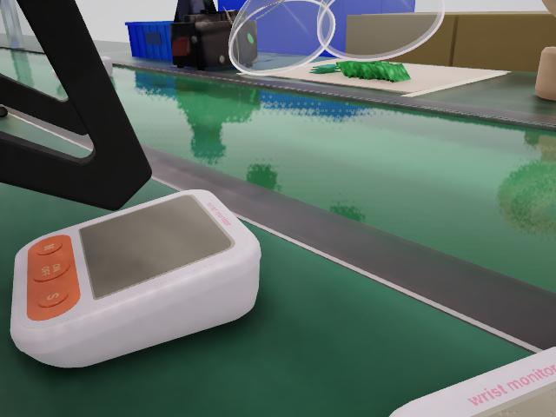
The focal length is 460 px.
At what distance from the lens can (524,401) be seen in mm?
91

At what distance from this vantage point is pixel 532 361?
0.100m

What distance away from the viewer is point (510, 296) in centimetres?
17.7

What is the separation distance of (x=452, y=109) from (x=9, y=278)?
460 millimetres

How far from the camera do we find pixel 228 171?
1.131 feet

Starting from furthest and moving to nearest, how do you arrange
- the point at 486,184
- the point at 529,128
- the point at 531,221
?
the point at 529,128
the point at 486,184
the point at 531,221

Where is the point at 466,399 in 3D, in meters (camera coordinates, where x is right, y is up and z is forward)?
(0.038, -0.038, 0.091)

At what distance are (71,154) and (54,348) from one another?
27.2 cm

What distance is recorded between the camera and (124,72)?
91.9 centimetres

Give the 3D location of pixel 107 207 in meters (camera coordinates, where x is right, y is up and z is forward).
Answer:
(-0.044, 0.000, 0.117)

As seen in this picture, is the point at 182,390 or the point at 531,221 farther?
the point at 531,221

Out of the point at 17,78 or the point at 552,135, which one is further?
the point at 17,78

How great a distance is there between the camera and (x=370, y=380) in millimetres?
139

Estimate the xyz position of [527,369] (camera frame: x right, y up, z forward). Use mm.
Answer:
(53, -34, 98)

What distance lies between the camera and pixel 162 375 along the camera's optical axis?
14.2 cm

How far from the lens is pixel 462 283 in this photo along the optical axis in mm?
186

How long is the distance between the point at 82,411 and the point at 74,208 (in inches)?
6.31

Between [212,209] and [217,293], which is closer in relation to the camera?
[217,293]

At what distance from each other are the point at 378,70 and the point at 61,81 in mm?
679

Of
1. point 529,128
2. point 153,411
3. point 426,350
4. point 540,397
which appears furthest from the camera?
point 529,128

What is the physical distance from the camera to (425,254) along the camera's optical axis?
0.208 metres

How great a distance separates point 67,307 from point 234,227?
60 mm
